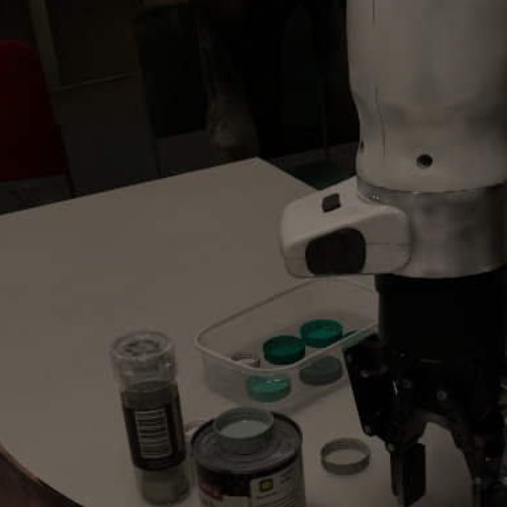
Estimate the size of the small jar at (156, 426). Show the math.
Actual size: about 14.0 cm
Edges: (139, 330), (170, 505)
Size in the image = sqrt((170 - 139)^2 + (505 - 330)^2) = 178 px
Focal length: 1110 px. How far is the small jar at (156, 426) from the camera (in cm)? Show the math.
Distance from the camera = focal length * actual size / size in the image = 1110 * 14.0 / 178 = 87.3 cm
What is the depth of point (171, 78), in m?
2.302
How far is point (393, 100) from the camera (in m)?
0.532
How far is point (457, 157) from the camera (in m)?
0.544
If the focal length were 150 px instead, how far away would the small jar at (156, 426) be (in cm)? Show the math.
Distance from the camera = focal length * actual size / size in the image = 150 * 14.0 / 178 = 11.8 cm
